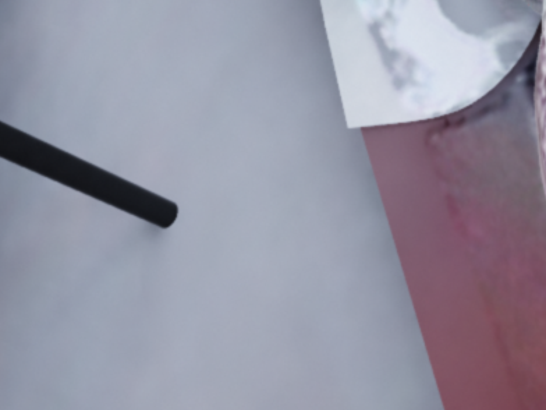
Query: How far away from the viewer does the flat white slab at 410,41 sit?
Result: Its depth is about 64.8 cm.
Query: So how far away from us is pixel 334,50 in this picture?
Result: Close to 70.4 cm.
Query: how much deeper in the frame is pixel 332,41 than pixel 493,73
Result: It's 11.0 cm deeper.
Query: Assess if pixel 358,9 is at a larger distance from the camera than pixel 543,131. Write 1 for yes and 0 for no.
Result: 1
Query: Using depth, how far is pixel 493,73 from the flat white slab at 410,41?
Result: Around 7.3 cm, point to point.
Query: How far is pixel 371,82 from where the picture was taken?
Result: Pixel 371,82 sits about 66.7 cm away.
